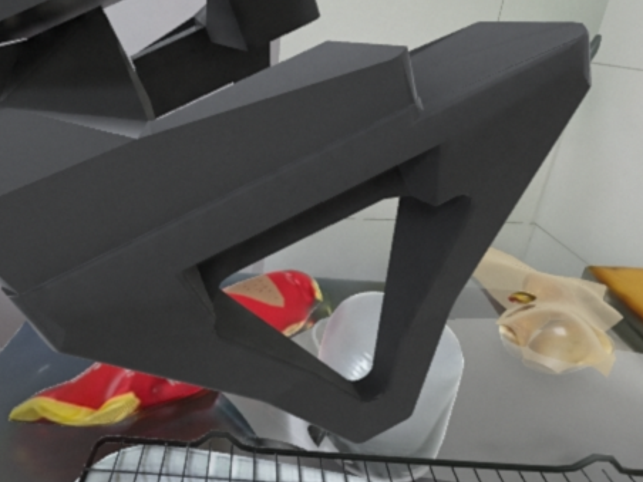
From the camera's point of view, is the surface at [226, 290] more than 18 cm away? (Y/N) Answer: Y
What distance separates the surface at [84, 272] from the surface at [377, 390]? [cm] Answer: 6.7
the surface at [124, 95] further from lens than the surface at [68, 378]
(Y/N) Answer: N
How far is the surface at [68, 378] to the surface at [124, 95]? [cm] Answer: 43.0
How much farther from the viewer is the surface at [231, 31] than the surface at [84, 272]? [cm] Answer: 6.5
Please verify whether the lens is less than 20 cm from the surface at [387, 341]. (Y/N) Answer: Y
